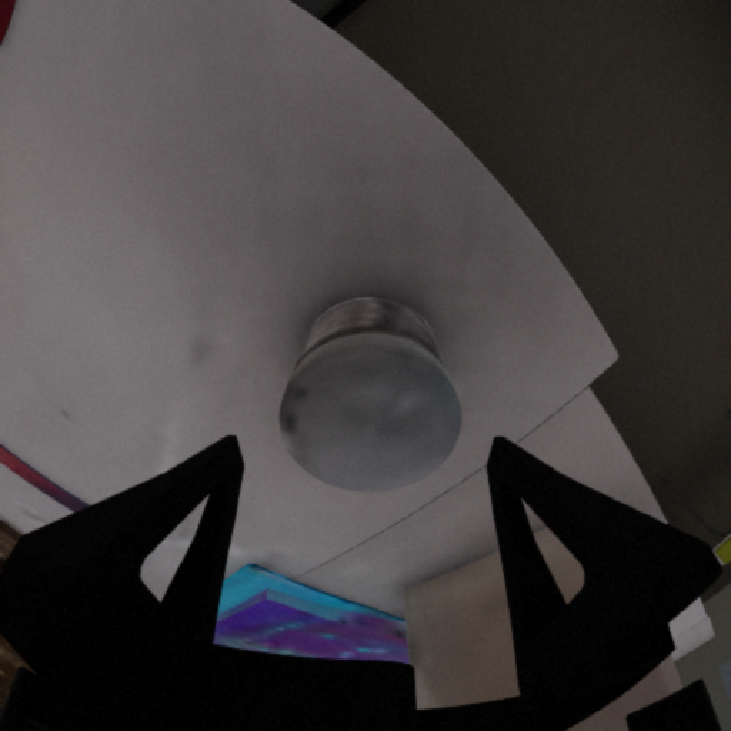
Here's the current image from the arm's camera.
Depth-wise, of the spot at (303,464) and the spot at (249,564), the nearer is the spot at (303,464).
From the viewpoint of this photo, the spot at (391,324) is 0.13 m away.
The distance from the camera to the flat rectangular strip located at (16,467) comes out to 0.22 m.
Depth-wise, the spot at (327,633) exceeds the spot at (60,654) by 0.26 m.
